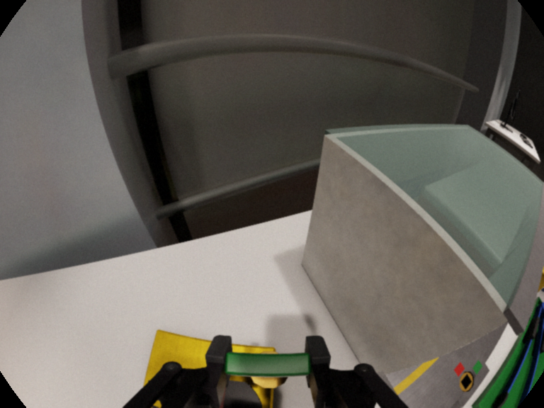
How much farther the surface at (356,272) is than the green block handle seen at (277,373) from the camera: 0.079m.
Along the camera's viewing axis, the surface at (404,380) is 0.115m out.
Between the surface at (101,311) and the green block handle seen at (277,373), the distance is 0.245m.
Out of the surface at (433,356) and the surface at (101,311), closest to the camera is the surface at (433,356).
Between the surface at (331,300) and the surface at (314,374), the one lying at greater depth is the surface at (331,300).
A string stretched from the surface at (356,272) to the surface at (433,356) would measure 0.082m.
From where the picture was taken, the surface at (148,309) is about 0.197m away.
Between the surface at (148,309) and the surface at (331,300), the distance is 0.196m.
